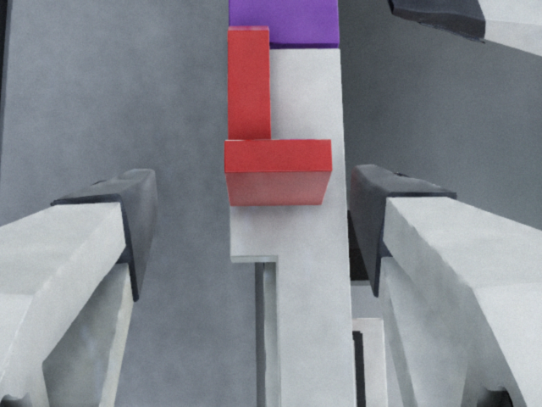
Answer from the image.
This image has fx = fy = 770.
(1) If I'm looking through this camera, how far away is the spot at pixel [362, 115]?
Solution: approx. 37.3 cm
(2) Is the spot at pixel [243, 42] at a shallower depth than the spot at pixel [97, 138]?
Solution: yes
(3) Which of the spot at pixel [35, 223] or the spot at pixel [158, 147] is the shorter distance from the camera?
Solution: the spot at pixel [35, 223]
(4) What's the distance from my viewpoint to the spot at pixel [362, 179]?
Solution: approx. 15.3 cm
